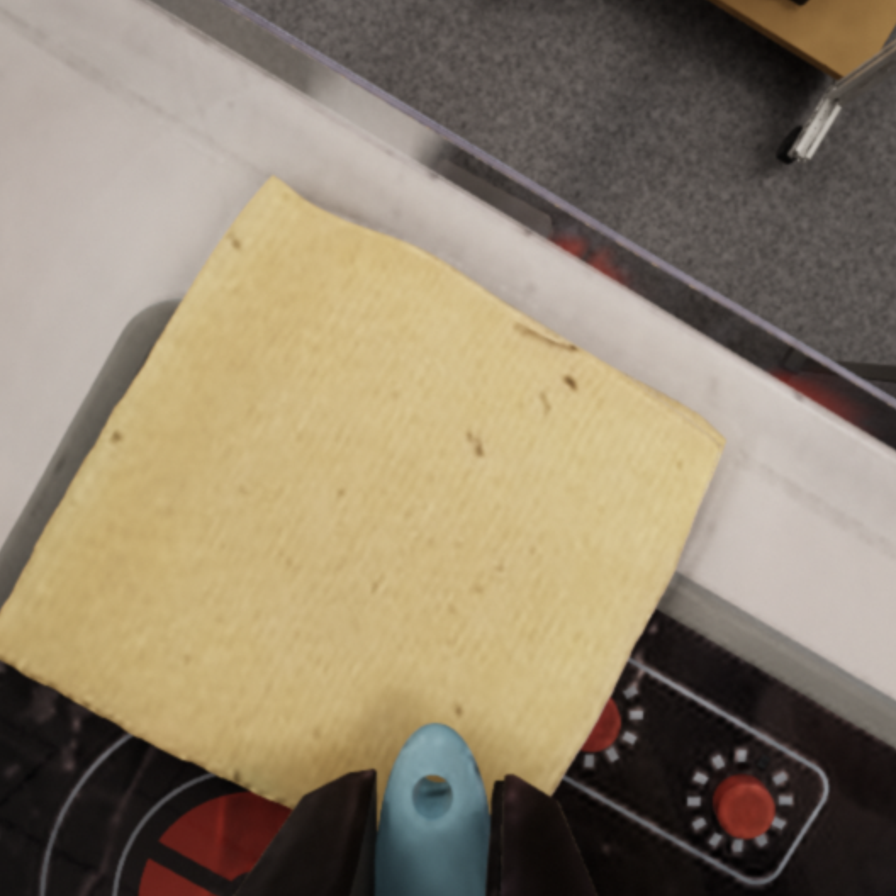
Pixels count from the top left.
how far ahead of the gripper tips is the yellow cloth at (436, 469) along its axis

17 mm

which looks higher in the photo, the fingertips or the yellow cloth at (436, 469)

the yellow cloth at (436, 469)

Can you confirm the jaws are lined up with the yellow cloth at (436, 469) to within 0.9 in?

no

